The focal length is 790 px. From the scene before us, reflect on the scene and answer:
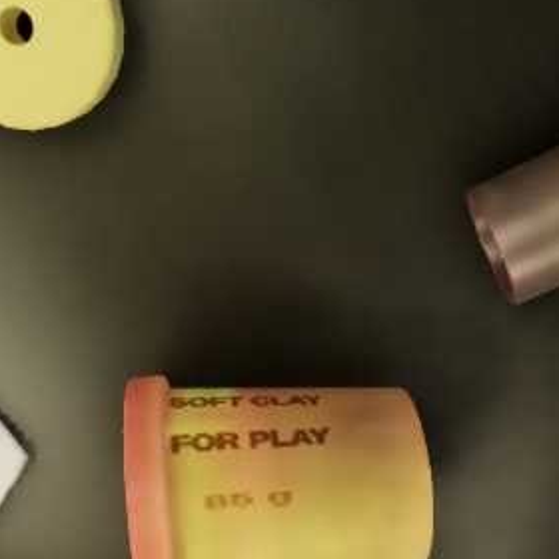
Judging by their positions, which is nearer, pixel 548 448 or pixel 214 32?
pixel 214 32

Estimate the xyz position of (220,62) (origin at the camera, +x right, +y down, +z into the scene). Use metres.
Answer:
(-0.012, -0.041, 0.162)

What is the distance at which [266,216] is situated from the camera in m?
0.17

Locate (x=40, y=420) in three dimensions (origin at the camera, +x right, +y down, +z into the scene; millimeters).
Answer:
(-56, 33, 183)

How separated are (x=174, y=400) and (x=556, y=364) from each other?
0.09 metres

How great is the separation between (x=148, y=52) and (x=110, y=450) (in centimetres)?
8.9

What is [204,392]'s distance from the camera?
0.16 m

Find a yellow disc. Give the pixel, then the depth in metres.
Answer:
[76,68], 0.152 metres

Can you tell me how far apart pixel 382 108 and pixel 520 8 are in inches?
1.21

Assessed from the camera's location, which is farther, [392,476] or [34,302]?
[34,302]

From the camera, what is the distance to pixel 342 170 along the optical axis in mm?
167

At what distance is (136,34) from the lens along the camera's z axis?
0.16 metres

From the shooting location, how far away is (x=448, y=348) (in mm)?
177

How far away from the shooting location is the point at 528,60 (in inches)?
6.33

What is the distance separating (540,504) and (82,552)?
11.6cm

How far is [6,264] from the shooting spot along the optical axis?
0.568ft

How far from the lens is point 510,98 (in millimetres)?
163
